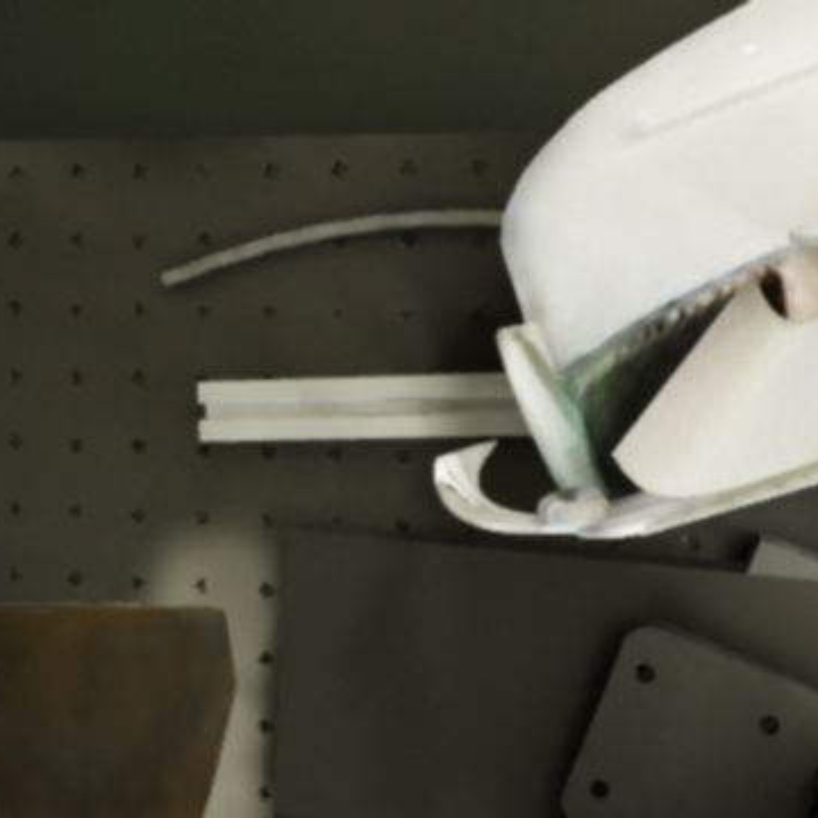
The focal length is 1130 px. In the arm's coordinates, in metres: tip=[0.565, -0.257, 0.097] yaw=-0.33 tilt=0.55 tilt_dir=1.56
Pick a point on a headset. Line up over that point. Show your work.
Headset: at (785, 148)
Going straight down, the gripper lands at: (641, 482)
Gap right in the image ≈ 0.033 m
Gap up in the image ≈ 0.079 m
Image right, in the arm's axes = (cos(yaw), sin(yaw)) = (cos(-0.33), sin(-0.33)) = (0.946, -0.324)
Image up, in the arm's axes = (-sin(yaw), cos(yaw)) = (0.324, 0.946)
Move = gap right × image right + gap up × image up = 0.033 × (0.946, -0.324) + 0.079 × (0.324, 0.946) = (0.057, 0.064) m
New position = tip + move = (0.565, -0.257) + (0.057, 0.064) = (0.622, -0.193) m
Length of the move = √(0.057² + 0.064²) = 0.086 m
Lined up to begin with (within 0.02 m)? 0.086 ≥ 0.02, so no
